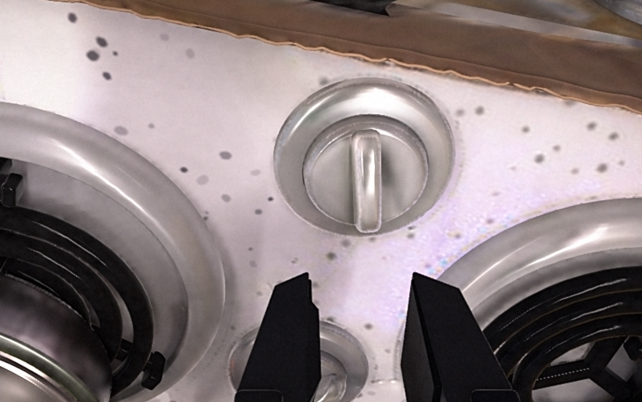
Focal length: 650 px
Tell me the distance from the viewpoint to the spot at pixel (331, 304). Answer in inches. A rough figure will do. About 9 in from the camera.
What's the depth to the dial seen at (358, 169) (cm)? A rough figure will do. About 17 cm from the camera.
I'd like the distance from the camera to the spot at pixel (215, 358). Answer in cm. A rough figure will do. Roughly 24 cm from the viewpoint.
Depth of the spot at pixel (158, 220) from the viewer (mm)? The spot at pixel (158, 220) sits about 186 mm away.
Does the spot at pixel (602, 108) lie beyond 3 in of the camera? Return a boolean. True
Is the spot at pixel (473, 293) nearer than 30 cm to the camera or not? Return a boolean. True
